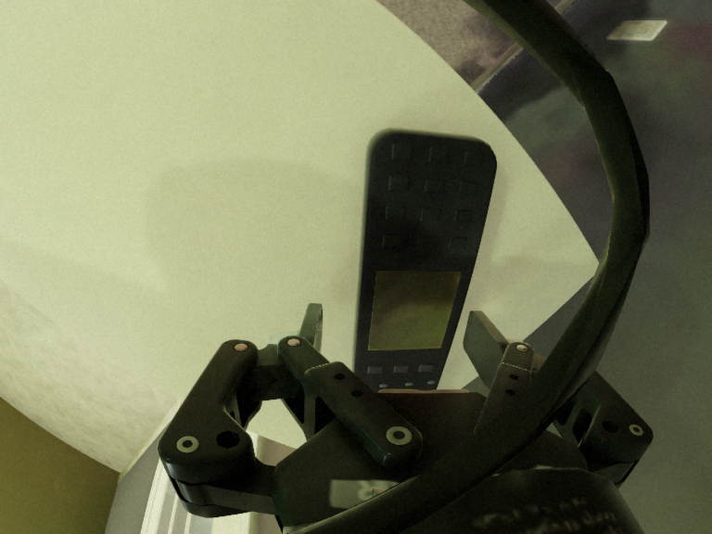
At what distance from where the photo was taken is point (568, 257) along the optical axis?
16.8 cm

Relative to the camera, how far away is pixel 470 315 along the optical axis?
6.40 inches

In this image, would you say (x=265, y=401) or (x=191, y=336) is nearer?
(x=191, y=336)

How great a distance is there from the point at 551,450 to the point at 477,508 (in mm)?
54

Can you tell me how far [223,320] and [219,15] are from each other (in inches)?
5.83

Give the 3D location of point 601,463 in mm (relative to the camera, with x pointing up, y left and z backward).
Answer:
(-58, -73, -70)

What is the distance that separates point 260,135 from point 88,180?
0.303ft

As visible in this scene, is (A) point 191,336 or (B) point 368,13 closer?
(B) point 368,13

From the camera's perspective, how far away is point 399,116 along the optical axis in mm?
126

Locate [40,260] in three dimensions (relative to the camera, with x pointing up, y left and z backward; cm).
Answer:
(0.4, 19.3, -14.3)

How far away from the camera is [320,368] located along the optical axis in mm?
96

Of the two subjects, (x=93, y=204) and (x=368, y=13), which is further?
(x=93, y=204)

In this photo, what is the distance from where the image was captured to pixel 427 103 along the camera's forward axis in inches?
4.87

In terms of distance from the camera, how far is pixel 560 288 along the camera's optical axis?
0.180m

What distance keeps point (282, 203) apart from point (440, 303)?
0.085 metres

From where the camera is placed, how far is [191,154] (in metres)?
0.127

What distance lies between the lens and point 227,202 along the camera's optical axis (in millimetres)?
140
